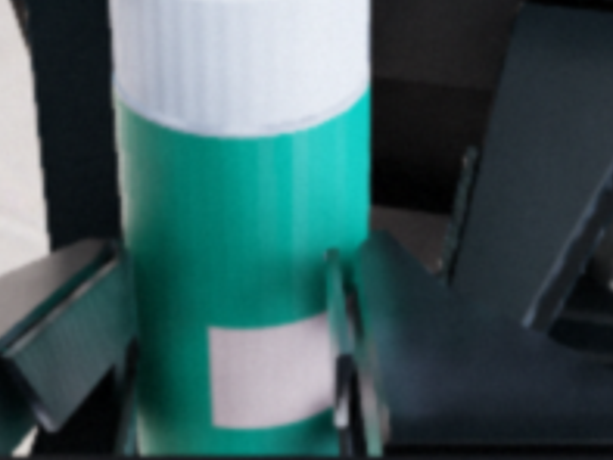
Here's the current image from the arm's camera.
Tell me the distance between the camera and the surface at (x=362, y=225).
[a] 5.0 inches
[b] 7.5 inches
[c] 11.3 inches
[b]

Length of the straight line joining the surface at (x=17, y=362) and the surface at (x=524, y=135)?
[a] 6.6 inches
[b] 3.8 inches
[b]

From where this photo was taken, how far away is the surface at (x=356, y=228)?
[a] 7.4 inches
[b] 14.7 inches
[a]

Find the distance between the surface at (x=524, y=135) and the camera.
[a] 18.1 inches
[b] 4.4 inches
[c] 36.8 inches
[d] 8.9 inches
[d]

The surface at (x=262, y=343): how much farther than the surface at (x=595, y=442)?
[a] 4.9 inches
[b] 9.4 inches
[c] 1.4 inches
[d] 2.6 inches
[d]

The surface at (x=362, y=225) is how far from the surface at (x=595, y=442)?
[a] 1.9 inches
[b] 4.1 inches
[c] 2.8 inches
[c]

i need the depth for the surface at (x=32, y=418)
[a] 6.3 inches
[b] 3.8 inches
[a]

